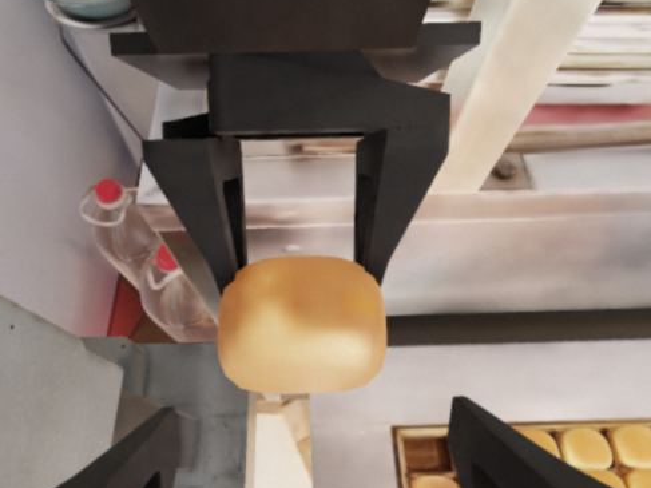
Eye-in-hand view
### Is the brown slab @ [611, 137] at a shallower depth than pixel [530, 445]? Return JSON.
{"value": false}

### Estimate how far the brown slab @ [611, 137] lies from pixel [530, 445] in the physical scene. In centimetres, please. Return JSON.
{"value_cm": 32.9}

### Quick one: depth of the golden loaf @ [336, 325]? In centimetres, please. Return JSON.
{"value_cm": 13.1}

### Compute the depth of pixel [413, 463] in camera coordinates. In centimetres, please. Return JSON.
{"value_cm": 56.1}

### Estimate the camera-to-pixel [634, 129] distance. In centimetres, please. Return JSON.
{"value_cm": 33.2}

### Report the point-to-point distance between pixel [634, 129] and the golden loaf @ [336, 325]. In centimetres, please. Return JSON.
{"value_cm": 32.5}

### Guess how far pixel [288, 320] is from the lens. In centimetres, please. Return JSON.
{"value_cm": 13.0}

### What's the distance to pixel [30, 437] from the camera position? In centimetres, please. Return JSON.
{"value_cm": 37.1}

